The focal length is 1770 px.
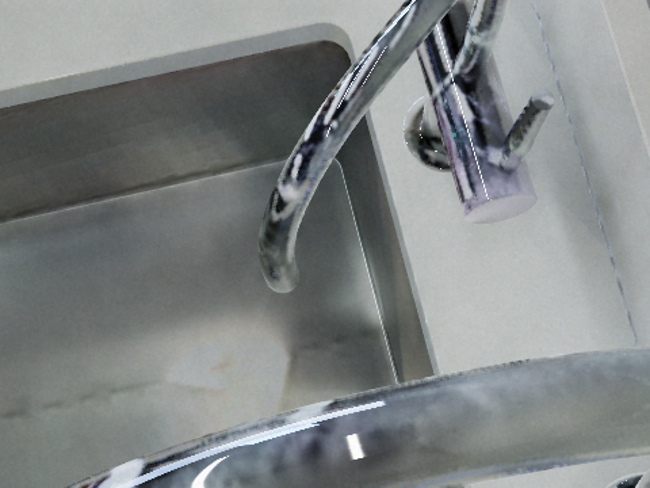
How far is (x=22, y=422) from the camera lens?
3.081 feet

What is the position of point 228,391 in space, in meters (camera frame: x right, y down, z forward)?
(-0.052, 0.078, 0.946)

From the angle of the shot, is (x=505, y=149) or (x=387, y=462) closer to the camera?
(x=387, y=462)

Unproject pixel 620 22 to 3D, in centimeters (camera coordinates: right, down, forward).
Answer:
(12.0, -9.0, 72.1)

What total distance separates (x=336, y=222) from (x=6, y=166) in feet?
0.61

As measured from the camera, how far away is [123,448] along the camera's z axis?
93.5 centimetres

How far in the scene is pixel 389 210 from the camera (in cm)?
85.0

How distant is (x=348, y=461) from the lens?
1.239 ft

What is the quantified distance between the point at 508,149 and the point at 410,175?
11.5 centimetres

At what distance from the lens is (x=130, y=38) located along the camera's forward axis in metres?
0.83

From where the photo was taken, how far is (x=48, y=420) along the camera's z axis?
940mm

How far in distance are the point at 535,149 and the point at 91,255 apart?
278mm

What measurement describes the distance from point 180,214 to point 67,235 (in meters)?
0.06

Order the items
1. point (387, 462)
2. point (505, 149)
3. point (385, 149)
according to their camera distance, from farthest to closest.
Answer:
point (385, 149), point (505, 149), point (387, 462)

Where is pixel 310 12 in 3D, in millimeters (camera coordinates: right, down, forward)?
(-7, -109, 835)

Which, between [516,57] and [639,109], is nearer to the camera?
[639,109]

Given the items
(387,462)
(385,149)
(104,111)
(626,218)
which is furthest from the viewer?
(104,111)

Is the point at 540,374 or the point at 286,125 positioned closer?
the point at 540,374

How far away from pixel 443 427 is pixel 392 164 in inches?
17.25

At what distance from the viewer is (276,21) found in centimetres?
83.3

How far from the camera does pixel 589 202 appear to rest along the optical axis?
31.74 inches

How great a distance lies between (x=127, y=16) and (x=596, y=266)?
0.25 metres

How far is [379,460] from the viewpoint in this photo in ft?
1.24
